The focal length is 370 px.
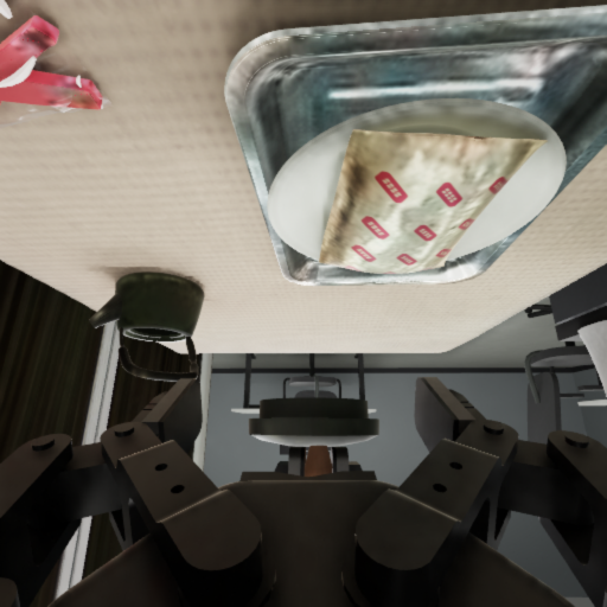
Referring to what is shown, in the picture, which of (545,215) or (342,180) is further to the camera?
(545,215)

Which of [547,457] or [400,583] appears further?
[547,457]

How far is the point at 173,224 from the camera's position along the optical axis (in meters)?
0.306

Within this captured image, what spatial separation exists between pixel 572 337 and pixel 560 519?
0.609 meters

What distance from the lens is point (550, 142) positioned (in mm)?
185

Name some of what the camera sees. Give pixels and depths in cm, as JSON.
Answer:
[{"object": "gold packet", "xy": [395, 228], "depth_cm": 23.3}, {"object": "black lid", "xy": [308, 413], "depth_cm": 15.3}]

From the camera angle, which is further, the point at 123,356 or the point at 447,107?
the point at 123,356

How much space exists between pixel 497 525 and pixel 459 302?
44.0cm

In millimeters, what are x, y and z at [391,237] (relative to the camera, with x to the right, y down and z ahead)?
(59, -44, 244)

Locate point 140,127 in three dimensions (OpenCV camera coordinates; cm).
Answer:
(-9.2, -9.9, 20.7)

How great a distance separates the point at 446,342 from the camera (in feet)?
2.382

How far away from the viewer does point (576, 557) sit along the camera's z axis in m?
0.083

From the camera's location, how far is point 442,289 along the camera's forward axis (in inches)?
17.73

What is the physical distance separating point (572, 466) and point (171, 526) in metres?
0.087

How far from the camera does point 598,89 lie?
17.3 centimetres

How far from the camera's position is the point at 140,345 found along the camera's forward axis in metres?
0.998

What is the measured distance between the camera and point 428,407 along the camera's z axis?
0.130 meters
